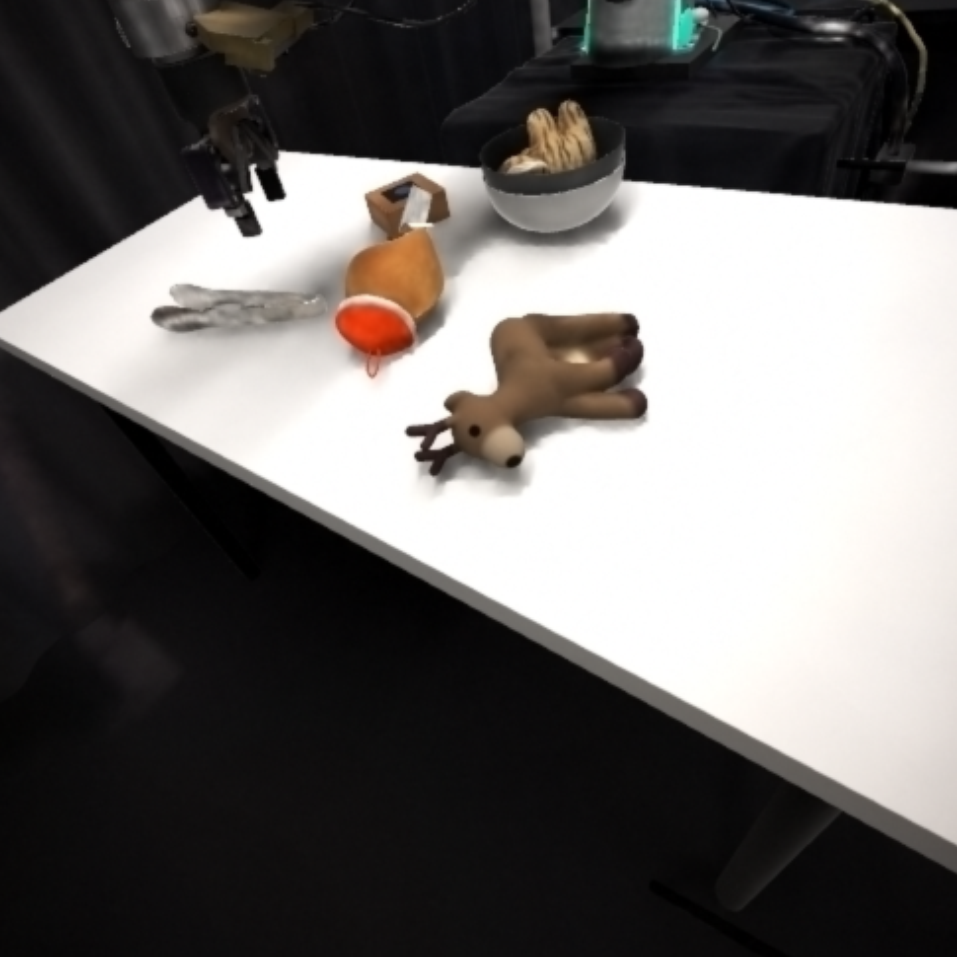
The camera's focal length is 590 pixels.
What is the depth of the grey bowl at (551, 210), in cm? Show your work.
Physical span ~ 14.4 cm
Edge pixels: (497, 209), (619, 185)
Apparent span = sqrt((619 - 497)**2 + (209 - 185)**2) = 124 px
Distance = focal length * physical span / apparent span = 590 * 14.4 / 124 = 68.5 cm
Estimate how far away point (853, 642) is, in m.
0.340
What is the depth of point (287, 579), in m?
1.350
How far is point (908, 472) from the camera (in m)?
0.409
